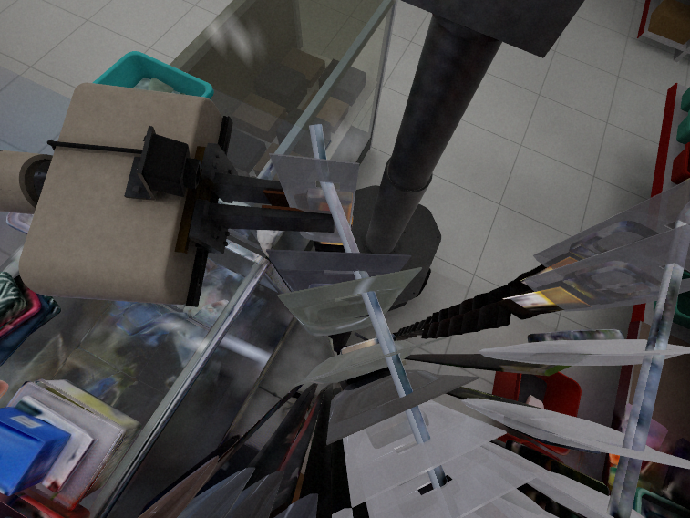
Where along the depth axis is the folded pink pouch at <37, 305>, counting from the camera?
The depth is 69.4 cm.
Please tell me the depth of the grey metal bar at <640, 439> as seen from the camera.
Roughly 12.5 cm.
distance from camera to the blue box at <22, 444>?
50.0 cm or so.
